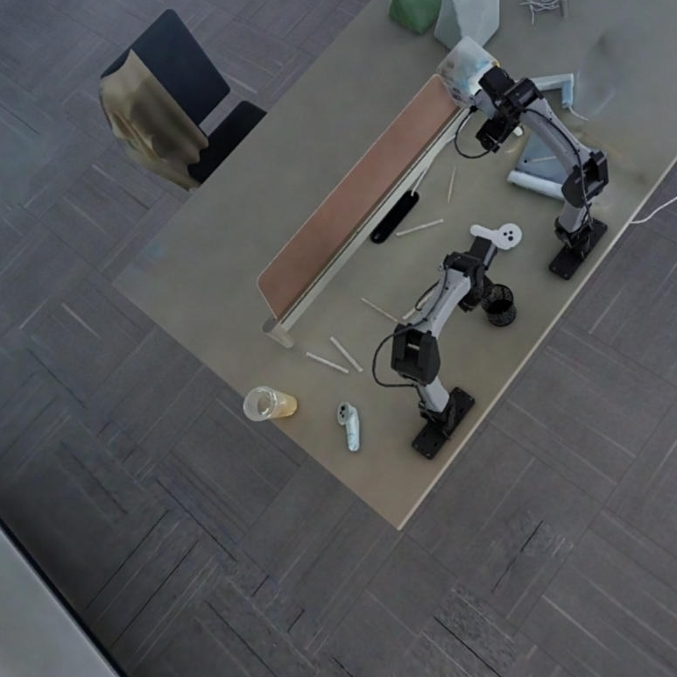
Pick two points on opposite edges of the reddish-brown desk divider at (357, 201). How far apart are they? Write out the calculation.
Physical span ≈ 85.8 cm
Opposite edges: (262, 327), (446, 86)
Span in pixels = √((446 − 262)² + (327 − 86)²) = 303 px
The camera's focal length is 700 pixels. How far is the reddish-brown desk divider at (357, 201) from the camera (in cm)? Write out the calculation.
Depth = focal length × physical span ÷ span in pixels = 700 × 85.8 ÷ 303 = 198.2 cm
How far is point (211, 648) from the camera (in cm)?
250.9
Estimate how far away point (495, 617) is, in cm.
234.6
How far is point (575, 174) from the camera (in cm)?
153.2
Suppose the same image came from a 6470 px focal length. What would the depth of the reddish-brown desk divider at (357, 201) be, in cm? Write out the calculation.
Depth = focal length × physical span ÷ span in pixels = 6470 × 85.8 ÷ 303 = 1832.1 cm
